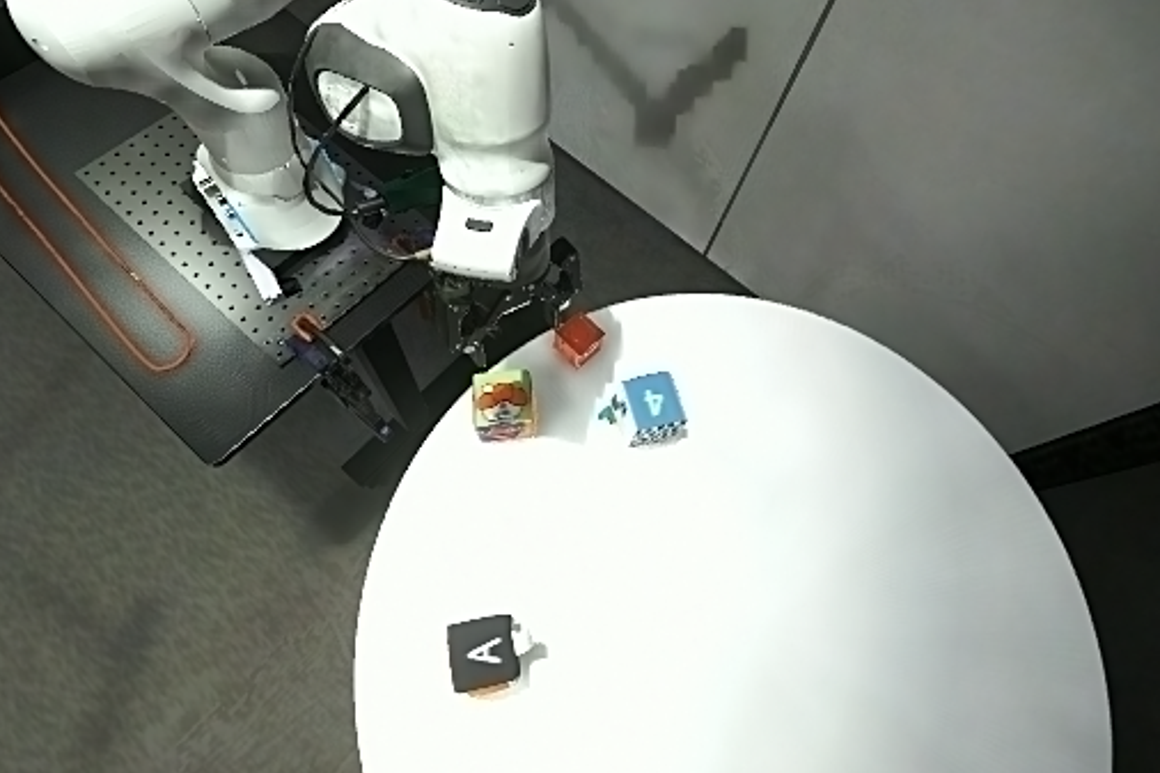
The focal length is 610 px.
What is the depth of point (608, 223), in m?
1.892
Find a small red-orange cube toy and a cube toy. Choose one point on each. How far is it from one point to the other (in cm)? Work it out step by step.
Small red-orange cube toy: pixel (590, 338), depth ≈ 88.2 cm
Cube toy: pixel (477, 670), depth ≈ 68.5 cm
Difference across the image ≈ 41.2 cm
Depth difference = 88.2 − 68.5 = 19.7 cm
Total distance = √(difference across the image² + depth difference²) = √(41.2² + 19.7²) = 45.7 cm
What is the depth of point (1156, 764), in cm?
86.2
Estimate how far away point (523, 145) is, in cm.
42.1
